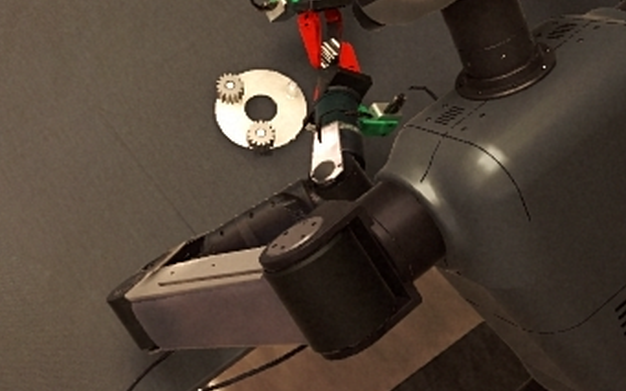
### depth of the silver carrier plate at pixel [296, 112]
(in meters)
1.42m.

### For this image, determine the depth of the spot at [133, 24]. (in meters)
1.47m.

### Measure the straight-line distance from the spot at [292, 131] to the spot at [294, 103]. (in meters)
0.05m.

### what is distance of the spot at [292, 131] to the camera
(in meters)
1.40m.

### Depth of the spot at [175, 41] from the viewer? (in meters)
1.46m.

